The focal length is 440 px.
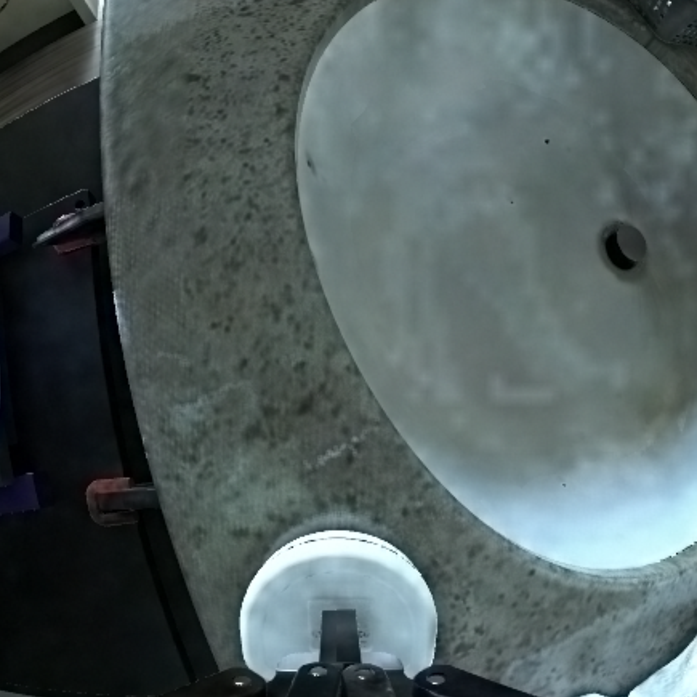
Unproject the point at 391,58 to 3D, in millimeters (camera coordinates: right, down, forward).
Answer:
(34, -222, 283)

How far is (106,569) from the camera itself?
262mm

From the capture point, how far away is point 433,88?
0.31m

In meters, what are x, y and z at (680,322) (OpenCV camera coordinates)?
(0.308, -0.030, 0.326)

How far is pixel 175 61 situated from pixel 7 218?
0.672 feet

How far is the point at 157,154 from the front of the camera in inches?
7.89

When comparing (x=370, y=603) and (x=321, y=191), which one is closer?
(x=370, y=603)

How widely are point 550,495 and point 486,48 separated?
35.7 centimetres

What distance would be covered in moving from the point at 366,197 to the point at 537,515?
0.24m

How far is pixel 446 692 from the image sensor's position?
0.08 metres

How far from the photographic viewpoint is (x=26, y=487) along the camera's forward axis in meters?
0.25

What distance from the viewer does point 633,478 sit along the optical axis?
26.0 cm

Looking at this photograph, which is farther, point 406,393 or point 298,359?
point 406,393

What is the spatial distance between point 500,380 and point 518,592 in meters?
0.17

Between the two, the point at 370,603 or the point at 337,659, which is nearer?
the point at 337,659

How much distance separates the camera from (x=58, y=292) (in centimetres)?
29.0

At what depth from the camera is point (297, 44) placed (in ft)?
0.69

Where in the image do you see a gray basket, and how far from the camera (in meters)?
(672, 26), 0.202 meters
